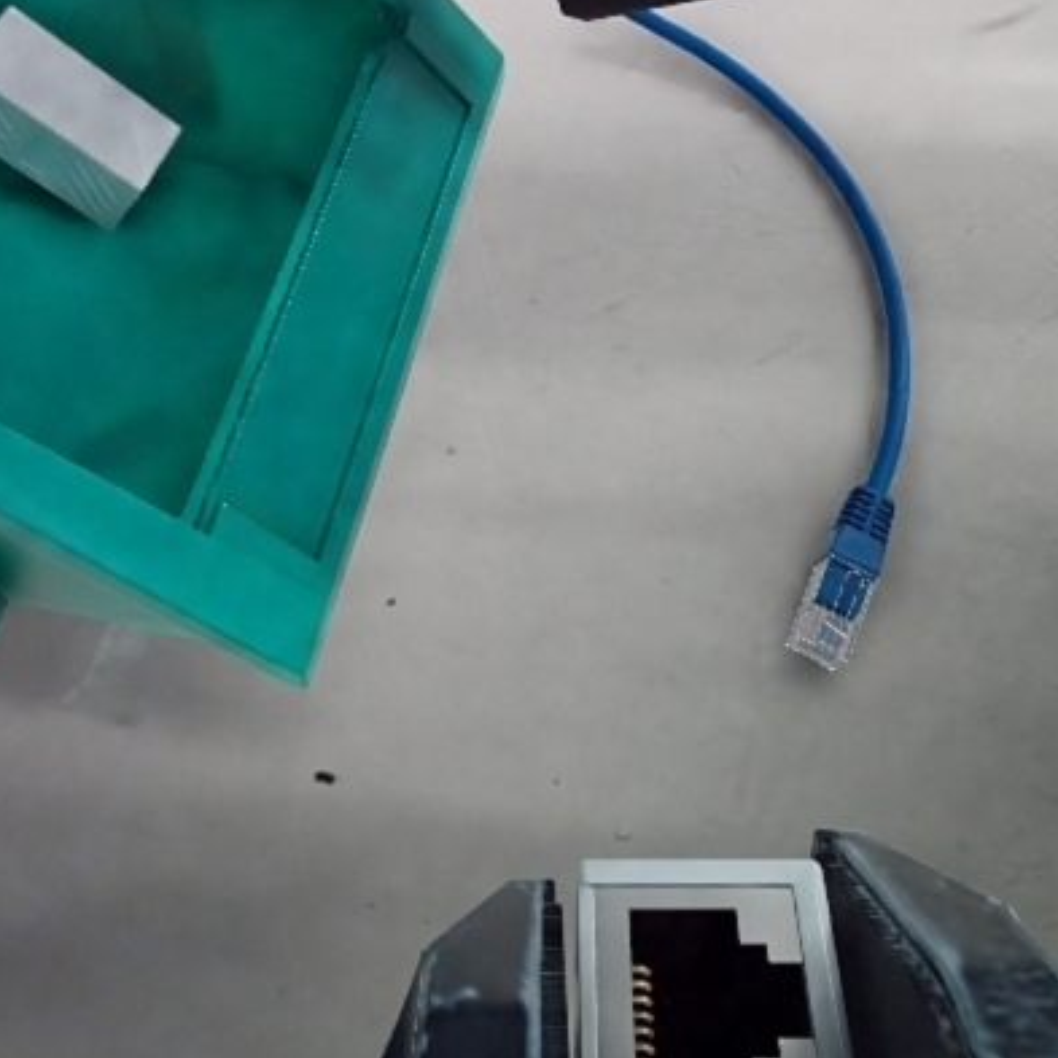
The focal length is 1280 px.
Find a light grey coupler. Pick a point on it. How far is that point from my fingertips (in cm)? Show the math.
Where the fingertips would meet: pixel (679, 888), depth ≈ 10.0 cm
Light grey coupler: pixel (76, 125), depth ≈ 22.4 cm
Ahead = object depth − fingertip depth = 22.4 − 10.0 = 12.4 cm
Right of the fingertips ≈ -9.3 cm
Down from the fingertips ≈ -9.3 cm
Total distance = √(ahead² + right² + down²) = √(12.4² + (-9.3)² + (-9.3)²) = 18.1 cm
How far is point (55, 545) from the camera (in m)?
0.148
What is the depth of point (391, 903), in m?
0.243
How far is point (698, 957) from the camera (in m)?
0.089
